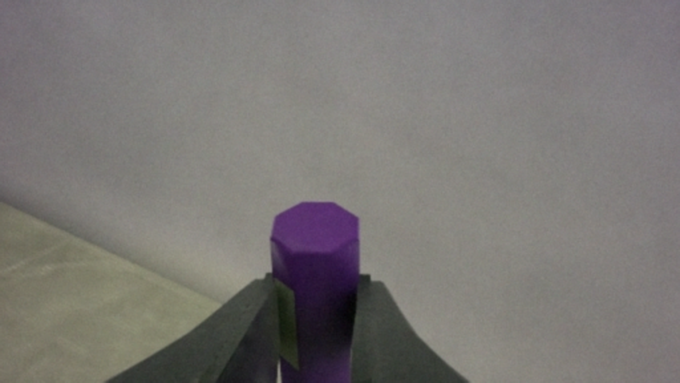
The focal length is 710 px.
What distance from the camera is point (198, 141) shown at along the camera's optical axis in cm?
56.9

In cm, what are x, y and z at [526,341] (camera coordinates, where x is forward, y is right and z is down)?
(48.8, 12.9, 10.3)

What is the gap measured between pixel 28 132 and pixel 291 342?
2.091 feet

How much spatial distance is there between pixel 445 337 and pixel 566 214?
0.154 meters

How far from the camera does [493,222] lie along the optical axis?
0.453m

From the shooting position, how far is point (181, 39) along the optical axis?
0.521 m

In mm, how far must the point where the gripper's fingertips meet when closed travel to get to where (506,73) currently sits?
284

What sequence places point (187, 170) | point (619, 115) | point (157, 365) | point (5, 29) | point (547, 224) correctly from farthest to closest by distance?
point (5, 29)
point (187, 170)
point (547, 224)
point (619, 115)
point (157, 365)

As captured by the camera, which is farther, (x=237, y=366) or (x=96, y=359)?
(x=96, y=359)

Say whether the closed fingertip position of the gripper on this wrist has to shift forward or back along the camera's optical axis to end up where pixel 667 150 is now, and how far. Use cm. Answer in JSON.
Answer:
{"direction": "forward", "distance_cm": 22.7}

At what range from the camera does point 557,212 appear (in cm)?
42.4

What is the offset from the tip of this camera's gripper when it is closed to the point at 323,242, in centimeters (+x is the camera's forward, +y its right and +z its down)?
(-1.2, 0.1, -0.6)

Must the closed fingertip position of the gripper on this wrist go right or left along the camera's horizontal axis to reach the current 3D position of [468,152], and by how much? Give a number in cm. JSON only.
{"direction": "right", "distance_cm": 8.4}

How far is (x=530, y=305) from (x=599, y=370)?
0.062 meters

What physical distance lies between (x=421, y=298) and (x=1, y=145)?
48.6 centimetres

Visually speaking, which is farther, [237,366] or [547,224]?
[547,224]

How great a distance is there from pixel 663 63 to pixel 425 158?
15.5cm

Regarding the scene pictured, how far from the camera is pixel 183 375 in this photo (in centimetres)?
9.1

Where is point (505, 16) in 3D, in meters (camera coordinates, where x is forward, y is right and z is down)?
(0.381, 0.089, -0.094)

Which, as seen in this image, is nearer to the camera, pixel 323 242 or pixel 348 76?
pixel 323 242

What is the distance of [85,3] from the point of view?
21.99 inches

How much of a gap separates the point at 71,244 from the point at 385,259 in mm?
385

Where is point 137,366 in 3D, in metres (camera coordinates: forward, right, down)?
(0.095, -0.027, 0.023)

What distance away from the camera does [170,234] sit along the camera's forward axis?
65.7cm

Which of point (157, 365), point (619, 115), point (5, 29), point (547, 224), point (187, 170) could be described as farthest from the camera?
point (5, 29)

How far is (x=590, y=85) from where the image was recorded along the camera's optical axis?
1.231 feet

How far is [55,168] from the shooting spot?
0.708 meters
